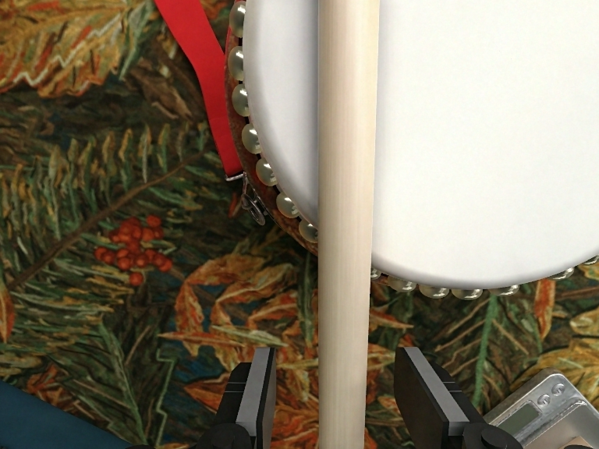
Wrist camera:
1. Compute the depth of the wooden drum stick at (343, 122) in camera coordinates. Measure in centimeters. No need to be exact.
8
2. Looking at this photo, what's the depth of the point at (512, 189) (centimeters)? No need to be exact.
10
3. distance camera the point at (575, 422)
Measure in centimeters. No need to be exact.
23
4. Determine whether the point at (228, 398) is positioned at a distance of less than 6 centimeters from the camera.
no
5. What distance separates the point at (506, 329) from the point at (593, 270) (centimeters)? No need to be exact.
7
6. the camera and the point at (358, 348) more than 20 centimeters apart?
no
